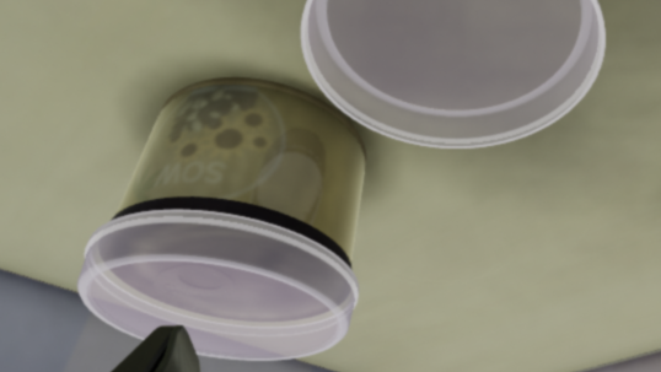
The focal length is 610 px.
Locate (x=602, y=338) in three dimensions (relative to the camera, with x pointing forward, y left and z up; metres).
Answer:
(0.349, -0.161, -0.091)

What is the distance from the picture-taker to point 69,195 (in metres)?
0.287

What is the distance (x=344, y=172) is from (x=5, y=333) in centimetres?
23.2

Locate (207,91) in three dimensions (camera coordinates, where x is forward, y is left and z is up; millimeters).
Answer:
(206, 38, 31)

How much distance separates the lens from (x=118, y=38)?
0.658ft

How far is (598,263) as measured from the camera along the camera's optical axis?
0.276 metres

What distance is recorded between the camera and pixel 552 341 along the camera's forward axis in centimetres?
36.2

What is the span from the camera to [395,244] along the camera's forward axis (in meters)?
0.286

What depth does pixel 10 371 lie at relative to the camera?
1.133 feet

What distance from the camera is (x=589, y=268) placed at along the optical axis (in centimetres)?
28.1

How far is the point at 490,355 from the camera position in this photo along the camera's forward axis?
39.2 centimetres

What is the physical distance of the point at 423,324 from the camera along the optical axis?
0.362m

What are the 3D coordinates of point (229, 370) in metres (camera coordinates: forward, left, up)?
(0.408, 0.059, -0.113)
